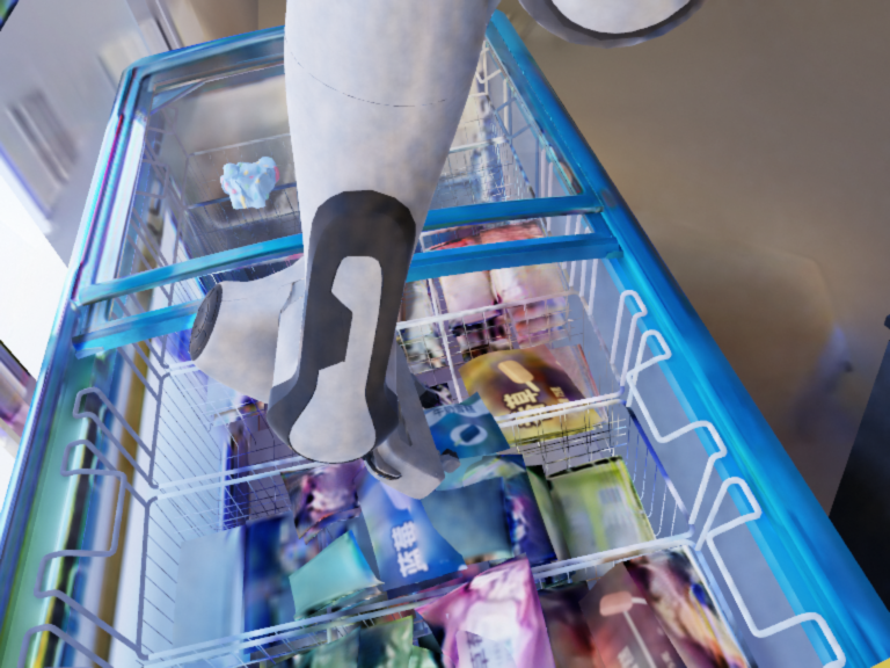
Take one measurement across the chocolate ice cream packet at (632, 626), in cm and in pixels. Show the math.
Real size ≈ 5.7 cm
Endpoints: (598, 648), (653, 614)
Size in pixels = √((653 − 598)² + (648 − 614)²) = 65 px
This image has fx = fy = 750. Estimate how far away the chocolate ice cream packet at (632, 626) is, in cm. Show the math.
Distance = focal length × real size ÷ size in pixels = 750 × 5.7 ÷ 65 = 65.8 cm
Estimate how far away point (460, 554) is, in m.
0.715
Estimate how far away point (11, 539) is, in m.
0.635
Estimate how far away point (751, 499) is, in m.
0.623
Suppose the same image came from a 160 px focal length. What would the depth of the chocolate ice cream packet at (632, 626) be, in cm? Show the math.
Distance = focal length × real size ÷ size in pixels = 160 × 5.7 ÷ 65 = 14.0 cm
